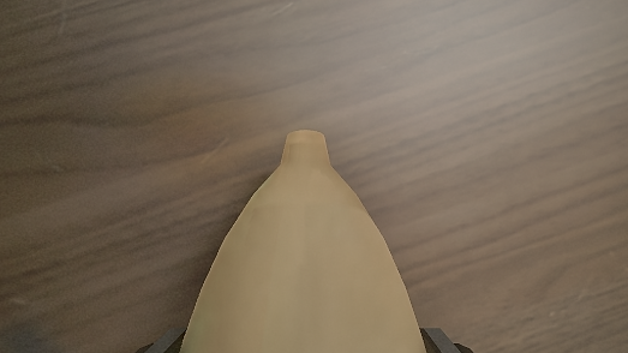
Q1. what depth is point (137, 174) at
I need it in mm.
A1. It's 199 mm away.

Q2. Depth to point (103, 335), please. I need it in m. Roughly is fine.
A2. The camera is 0.20 m from point (103, 335).

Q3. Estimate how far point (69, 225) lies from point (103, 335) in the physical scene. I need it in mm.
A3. Best guess: 44 mm.

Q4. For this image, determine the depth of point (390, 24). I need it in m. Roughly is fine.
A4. That's 0.20 m.

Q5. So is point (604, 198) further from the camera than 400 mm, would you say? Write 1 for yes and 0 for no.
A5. 0

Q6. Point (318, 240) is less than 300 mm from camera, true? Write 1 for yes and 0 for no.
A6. 1

